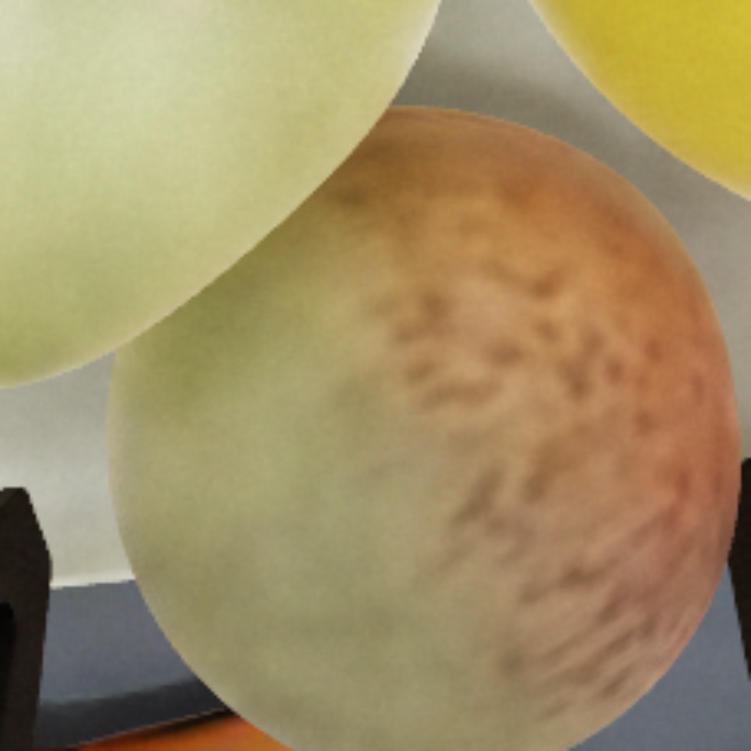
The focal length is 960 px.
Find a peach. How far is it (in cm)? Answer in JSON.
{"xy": [452, 380], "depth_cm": 8.4}
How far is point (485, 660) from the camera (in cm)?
8.7
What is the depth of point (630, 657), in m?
0.10
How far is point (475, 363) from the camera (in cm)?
8.4
